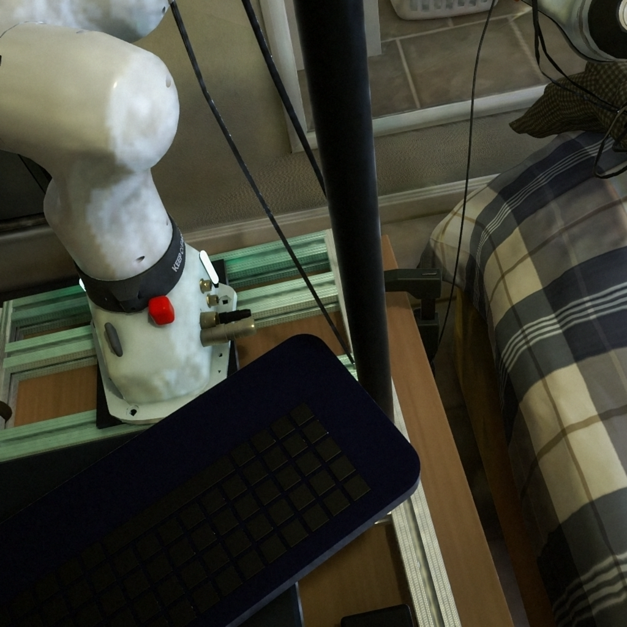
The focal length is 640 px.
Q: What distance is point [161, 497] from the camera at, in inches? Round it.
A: 20 inches.
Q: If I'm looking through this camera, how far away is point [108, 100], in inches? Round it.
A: 18 inches.
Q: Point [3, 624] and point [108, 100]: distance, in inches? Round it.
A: 15 inches.
